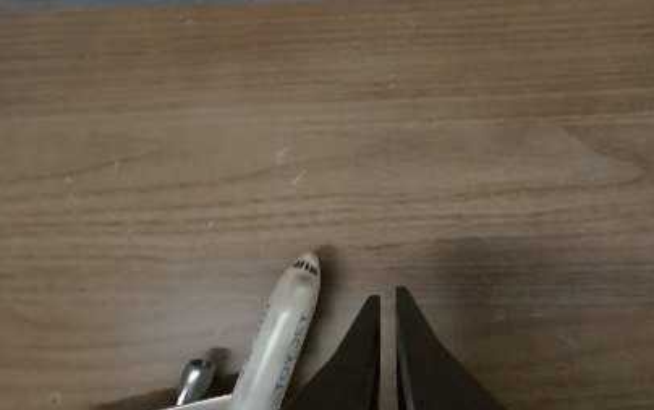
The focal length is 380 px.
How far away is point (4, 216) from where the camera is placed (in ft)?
0.653

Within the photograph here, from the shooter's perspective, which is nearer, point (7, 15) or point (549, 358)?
point (549, 358)

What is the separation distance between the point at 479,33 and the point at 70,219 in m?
0.203

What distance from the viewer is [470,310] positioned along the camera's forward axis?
0.152 m

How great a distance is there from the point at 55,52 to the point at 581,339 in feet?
0.890

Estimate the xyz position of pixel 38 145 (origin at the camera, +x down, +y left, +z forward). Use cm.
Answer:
(-2.9, 12.8, 20.0)

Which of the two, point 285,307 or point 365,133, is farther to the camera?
point 365,133

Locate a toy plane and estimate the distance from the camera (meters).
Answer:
(250,405), 0.143 meters

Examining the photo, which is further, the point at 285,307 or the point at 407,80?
the point at 407,80

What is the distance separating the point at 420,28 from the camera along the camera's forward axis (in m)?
0.167

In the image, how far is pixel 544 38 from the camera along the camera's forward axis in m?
0.154

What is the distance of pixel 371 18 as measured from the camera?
0.567ft

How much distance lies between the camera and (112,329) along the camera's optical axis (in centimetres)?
18.3

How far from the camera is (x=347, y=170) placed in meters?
0.168

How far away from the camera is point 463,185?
0.515ft

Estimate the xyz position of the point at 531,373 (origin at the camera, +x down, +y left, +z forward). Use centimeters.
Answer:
(6.7, -8.3, 14.5)

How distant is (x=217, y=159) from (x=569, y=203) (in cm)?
15.7

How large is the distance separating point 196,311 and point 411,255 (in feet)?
0.305
